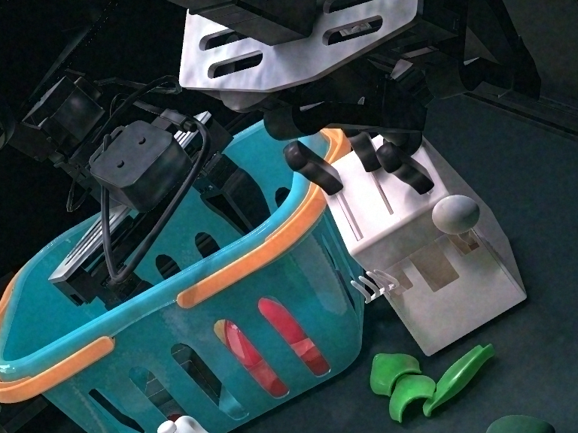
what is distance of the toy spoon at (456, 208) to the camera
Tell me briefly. Roughly 1.54 m.
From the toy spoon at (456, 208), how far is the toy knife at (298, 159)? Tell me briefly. About 0.10 m.
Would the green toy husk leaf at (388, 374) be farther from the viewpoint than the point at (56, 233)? nope
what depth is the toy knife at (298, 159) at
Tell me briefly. Somewhere near 1.54 m.
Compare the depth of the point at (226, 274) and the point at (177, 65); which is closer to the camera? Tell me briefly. The nearer one is the point at (226, 274).
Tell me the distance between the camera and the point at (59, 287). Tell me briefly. 1.68 m from the camera.
